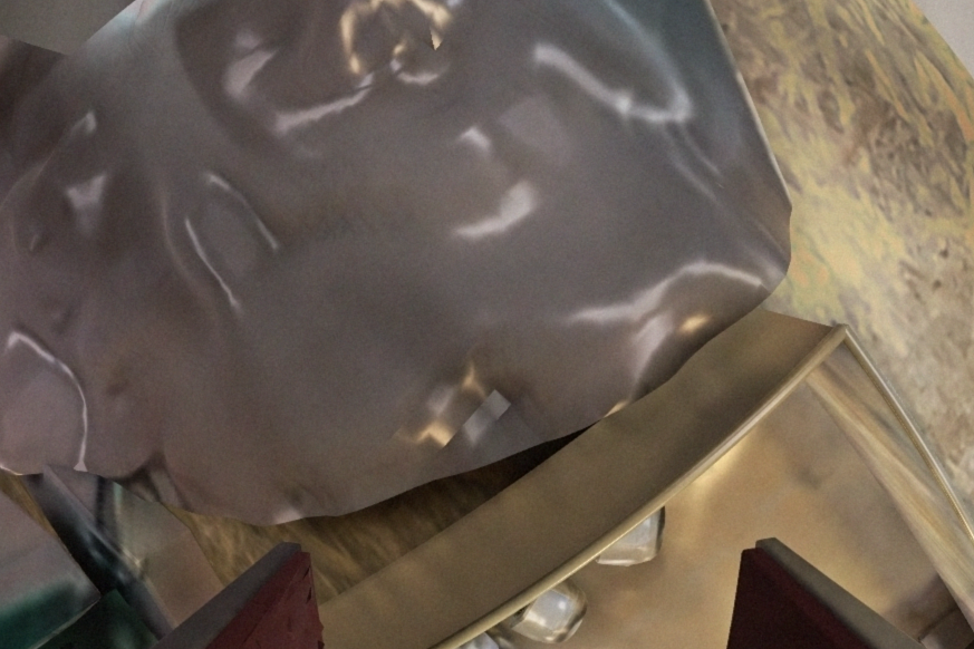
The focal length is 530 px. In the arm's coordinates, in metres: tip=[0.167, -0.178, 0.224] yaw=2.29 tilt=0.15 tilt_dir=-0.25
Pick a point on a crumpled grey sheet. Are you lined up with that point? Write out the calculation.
Crumpled grey sheet: at (483, 255)
Where the gripper would land: (566, 398)
Offset right in the image ≈ -0.025 m
Offset up in the image ≈ 0.058 m
Image right, in the arm's axes = (cos(yaw), sin(yaw)) = (cos(2.29), sin(2.29)) = (-0.659, 0.752)
Image up, in the arm's axes = (-sin(yaw), cos(yaw)) = (-0.752, -0.659)
Move = offset right × image right + offset up × image up = -0.025 × (-0.659, 0.752) + 0.058 × (-0.752, -0.659) = (-0.027, -0.057) m
New position = tip + move = (0.167, -0.178) + (-0.027, -0.057) = (0.140, -0.235) m
Length of the move = √((-0.027)² + (-0.057)²) = 0.063 m
Lined up (within 0.02 m)? 0.063 ≥ 0.02, so no
